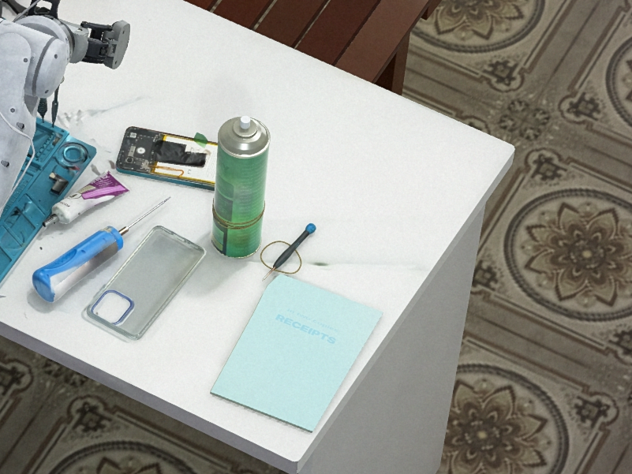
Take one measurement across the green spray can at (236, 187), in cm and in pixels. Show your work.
Physical span ~ 6.4 cm
Edges: (214, 186), (265, 190)
Apparent span = sqrt((265 - 214)**2 + (190 - 186)**2) = 51 px
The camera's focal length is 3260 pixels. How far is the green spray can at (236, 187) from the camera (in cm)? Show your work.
Depth = focal length * physical span / apparent span = 3260 * 6.4 / 51 = 409.1 cm
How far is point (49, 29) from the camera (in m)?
3.908
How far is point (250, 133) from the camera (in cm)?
397.2
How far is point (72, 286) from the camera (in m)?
4.085
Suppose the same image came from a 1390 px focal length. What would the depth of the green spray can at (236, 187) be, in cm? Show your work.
Depth = focal length * physical span / apparent span = 1390 * 6.4 / 51 = 174.4 cm
